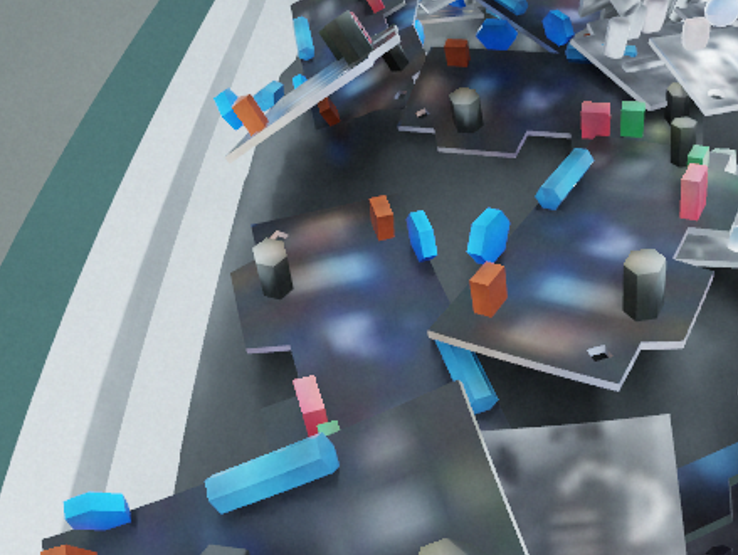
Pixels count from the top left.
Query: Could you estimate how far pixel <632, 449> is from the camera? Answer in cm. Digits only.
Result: 9.1
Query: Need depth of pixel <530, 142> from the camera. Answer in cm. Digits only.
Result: 18.2
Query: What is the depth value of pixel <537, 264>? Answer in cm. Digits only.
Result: 13.3
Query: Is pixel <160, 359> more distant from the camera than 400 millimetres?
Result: No
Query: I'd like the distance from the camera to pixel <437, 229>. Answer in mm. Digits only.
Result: 164
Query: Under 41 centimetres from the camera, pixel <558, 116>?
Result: Yes
